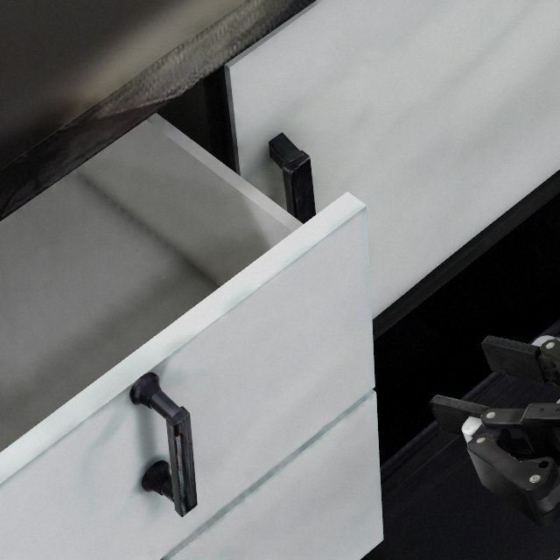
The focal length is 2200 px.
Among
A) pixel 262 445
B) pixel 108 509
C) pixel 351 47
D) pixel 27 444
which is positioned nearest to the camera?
pixel 27 444

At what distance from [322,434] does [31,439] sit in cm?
24.6

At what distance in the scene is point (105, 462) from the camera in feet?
3.744

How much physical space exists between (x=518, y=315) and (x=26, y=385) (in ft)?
2.140

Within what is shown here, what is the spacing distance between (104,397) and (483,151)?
0.503 metres

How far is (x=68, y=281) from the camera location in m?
1.357

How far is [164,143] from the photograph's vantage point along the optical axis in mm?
1286

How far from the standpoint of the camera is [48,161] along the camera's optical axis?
118.6cm

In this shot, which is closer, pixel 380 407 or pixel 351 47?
pixel 351 47

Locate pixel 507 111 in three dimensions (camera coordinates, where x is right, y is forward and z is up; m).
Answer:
(0.158, 1.526, 0.117)

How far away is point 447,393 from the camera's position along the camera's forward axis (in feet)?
6.374

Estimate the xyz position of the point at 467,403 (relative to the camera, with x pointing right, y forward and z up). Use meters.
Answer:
(0.099, 1.162, -0.065)

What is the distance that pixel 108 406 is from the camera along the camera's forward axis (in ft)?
3.651

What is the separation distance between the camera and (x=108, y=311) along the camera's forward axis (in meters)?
1.340

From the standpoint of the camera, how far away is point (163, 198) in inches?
52.52

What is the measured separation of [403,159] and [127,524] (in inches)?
14.92

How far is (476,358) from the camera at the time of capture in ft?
6.433

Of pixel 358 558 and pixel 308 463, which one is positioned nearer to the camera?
pixel 308 463

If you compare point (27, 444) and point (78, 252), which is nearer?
point (27, 444)

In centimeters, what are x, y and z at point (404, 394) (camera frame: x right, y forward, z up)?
(11.0, 194.5, -10.1)

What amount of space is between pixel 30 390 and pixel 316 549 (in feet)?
0.691

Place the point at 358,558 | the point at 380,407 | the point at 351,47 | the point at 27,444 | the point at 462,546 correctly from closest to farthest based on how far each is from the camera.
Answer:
1. the point at 27,444
2. the point at 351,47
3. the point at 358,558
4. the point at 462,546
5. the point at 380,407

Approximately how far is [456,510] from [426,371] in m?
0.345
